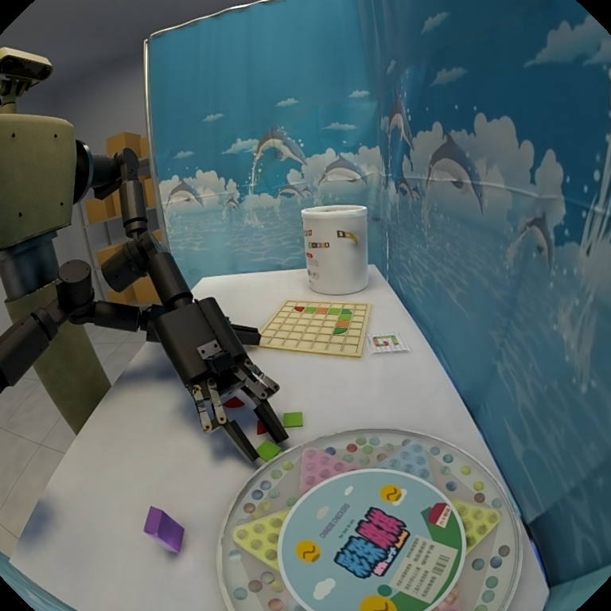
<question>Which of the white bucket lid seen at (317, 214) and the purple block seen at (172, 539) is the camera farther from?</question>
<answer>white bucket lid</answer>
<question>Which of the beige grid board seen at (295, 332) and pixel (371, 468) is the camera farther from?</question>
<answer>beige grid board seen at (295, 332)</answer>
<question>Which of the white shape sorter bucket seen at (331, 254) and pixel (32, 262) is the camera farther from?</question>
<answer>white shape sorter bucket seen at (331, 254)</answer>
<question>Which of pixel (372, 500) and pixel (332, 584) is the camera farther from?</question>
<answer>pixel (372, 500)</answer>
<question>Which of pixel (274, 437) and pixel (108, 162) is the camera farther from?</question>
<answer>pixel (108, 162)</answer>
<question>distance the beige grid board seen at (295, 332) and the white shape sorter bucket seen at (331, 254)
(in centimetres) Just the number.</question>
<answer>23</answer>
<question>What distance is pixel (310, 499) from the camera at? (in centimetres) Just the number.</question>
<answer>23</answer>
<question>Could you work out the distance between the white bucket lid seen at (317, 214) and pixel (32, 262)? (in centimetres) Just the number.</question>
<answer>63</answer>
